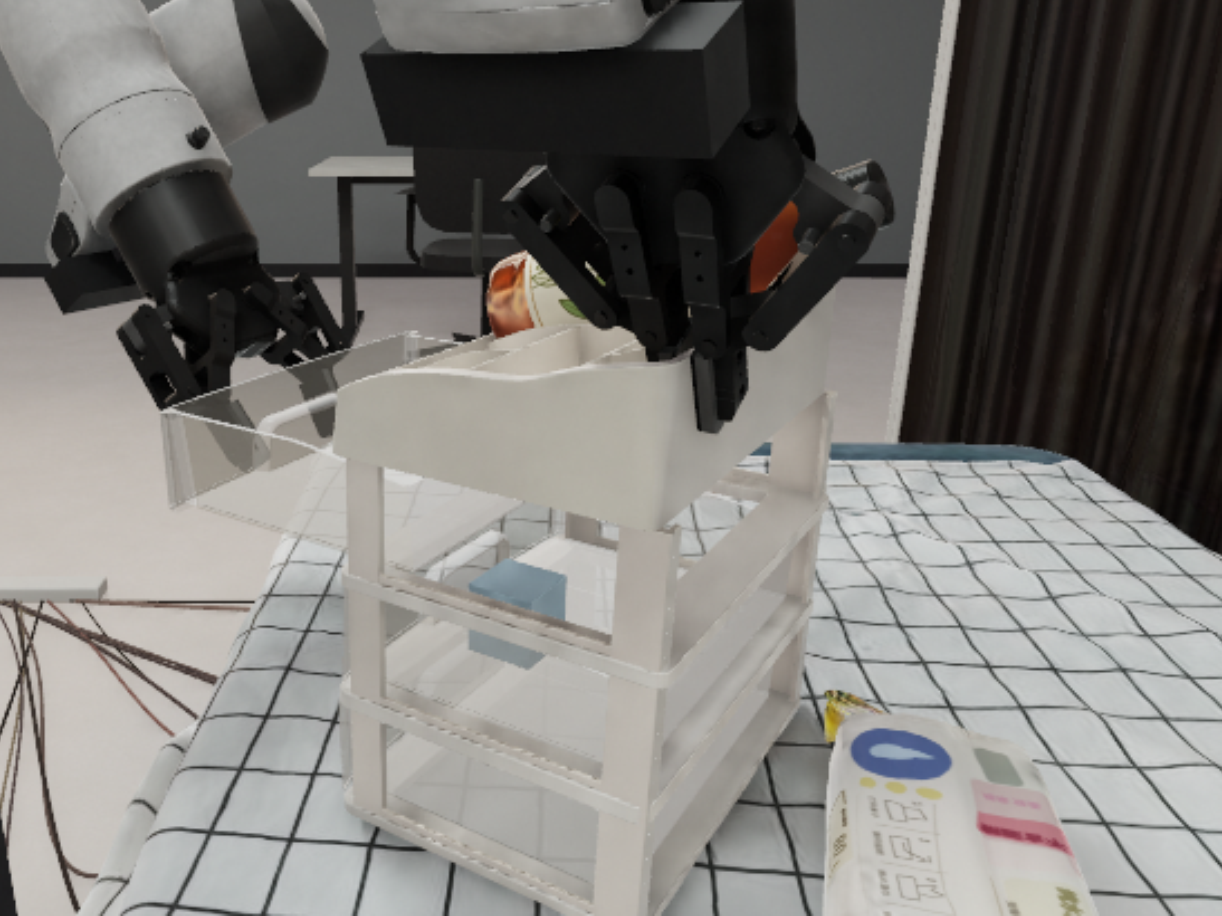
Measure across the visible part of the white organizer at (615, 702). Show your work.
Physical size ≈ 24.8 cm
Opposite edges: (495, 335), (555, 908)
Apparent size = √((555 - 495)² + (908 - 335)²) = 576 px
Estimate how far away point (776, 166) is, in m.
0.300
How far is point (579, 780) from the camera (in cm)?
42.2
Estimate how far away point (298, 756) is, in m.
0.549
